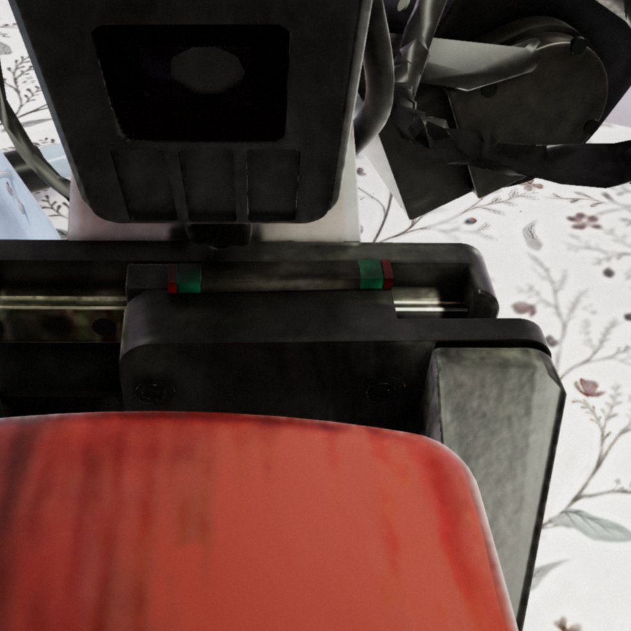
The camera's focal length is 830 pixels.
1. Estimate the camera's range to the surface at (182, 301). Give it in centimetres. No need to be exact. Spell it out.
Fourteen centimetres.
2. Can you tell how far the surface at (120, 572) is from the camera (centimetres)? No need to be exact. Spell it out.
Four centimetres.
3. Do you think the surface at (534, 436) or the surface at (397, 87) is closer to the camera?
The surface at (534, 436).
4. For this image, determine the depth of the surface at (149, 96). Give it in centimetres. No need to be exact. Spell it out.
Nine centimetres.
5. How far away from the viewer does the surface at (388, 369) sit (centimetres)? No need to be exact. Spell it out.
Fourteen centimetres.
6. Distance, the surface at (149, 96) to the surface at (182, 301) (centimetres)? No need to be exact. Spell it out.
Five centimetres.
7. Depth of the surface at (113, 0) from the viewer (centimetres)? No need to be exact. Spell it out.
Eight centimetres.
